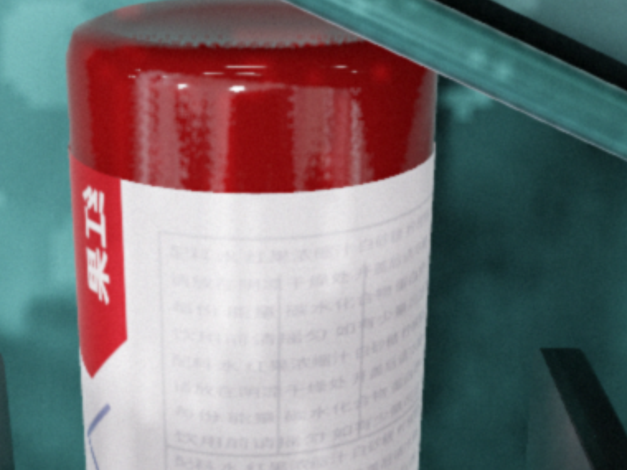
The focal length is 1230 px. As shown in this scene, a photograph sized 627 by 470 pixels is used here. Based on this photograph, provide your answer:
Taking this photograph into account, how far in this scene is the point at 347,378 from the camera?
5.46 inches

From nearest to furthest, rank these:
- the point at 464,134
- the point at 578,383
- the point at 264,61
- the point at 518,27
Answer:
the point at 518,27 < the point at 264,61 < the point at 578,383 < the point at 464,134

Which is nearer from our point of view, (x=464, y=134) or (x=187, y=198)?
(x=187, y=198)

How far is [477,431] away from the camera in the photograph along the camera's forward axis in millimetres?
187

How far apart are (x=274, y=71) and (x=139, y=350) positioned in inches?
1.41

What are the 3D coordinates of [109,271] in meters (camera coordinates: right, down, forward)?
(-0.023, 0.004, 0.138)

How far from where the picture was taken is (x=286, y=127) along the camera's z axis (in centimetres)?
12.6

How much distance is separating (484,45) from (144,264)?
2.09 inches

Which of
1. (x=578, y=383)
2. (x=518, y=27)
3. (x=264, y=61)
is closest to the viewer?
(x=518, y=27)

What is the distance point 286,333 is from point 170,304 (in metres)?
0.013

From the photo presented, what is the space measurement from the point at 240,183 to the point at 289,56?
0.014 m

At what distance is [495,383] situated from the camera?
185mm

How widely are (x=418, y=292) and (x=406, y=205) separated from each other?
13 millimetres

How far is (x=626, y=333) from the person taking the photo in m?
0.182

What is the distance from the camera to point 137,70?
0.128 meters

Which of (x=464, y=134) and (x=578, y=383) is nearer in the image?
(x=578, y=383)

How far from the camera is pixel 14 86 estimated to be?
6.60 inches

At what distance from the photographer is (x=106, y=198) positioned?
0.442 ft

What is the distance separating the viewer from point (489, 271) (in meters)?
0.179

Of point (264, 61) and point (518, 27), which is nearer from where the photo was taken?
point (518, 27)

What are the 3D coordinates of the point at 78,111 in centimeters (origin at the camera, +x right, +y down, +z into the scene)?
(-2.6, -1.4, 13.6)

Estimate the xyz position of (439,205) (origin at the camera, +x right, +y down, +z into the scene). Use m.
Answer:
(0.018, -0.004, 0.175)
